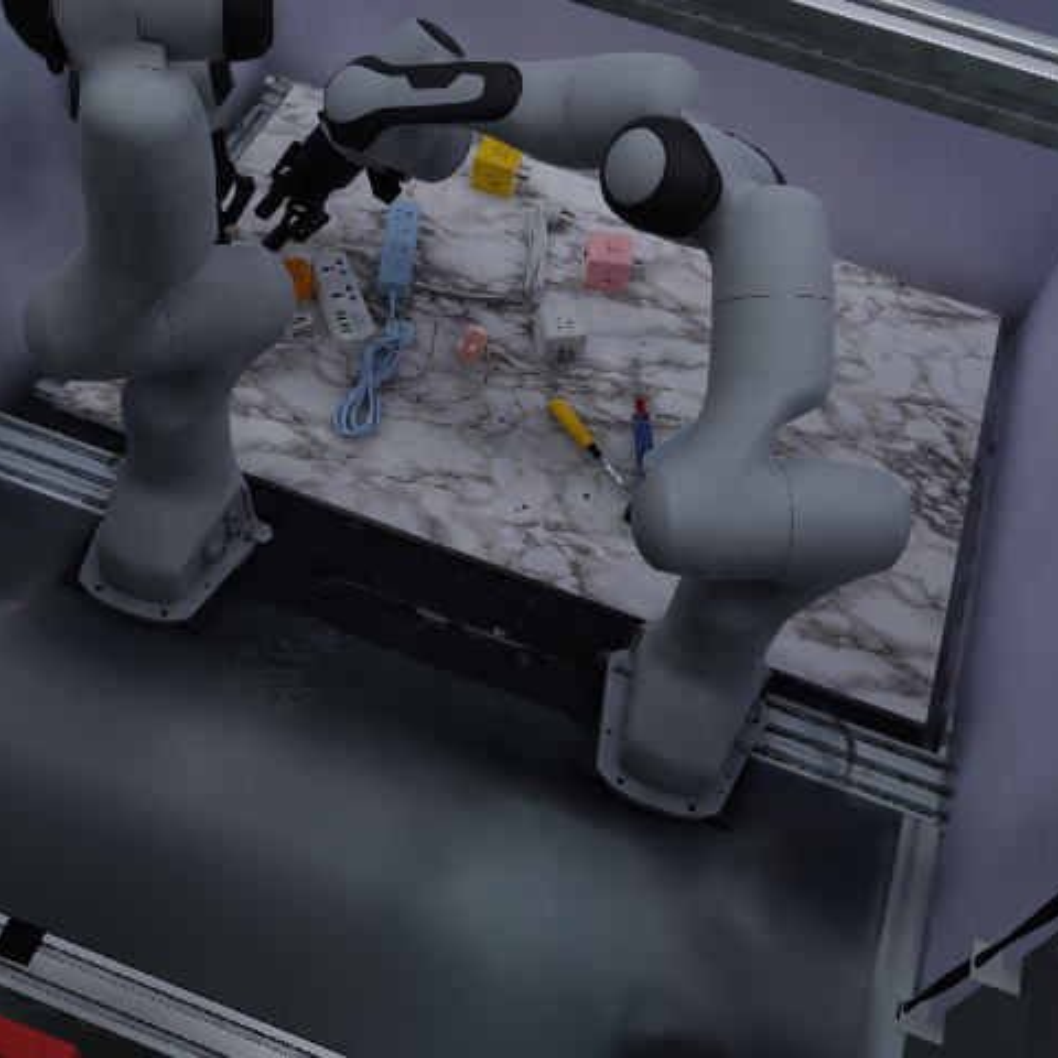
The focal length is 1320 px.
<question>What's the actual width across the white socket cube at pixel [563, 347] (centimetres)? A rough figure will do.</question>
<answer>7 centimeters or so.</answer>
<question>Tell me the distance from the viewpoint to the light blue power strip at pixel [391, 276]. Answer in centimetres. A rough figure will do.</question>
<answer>175 centimeters or so.</answer>
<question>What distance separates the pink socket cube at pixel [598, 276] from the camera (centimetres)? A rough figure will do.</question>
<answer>180 centimeters, roughly.</answer>
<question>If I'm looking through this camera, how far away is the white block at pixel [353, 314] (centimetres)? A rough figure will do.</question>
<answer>It's 171 centimeters away.</answer>
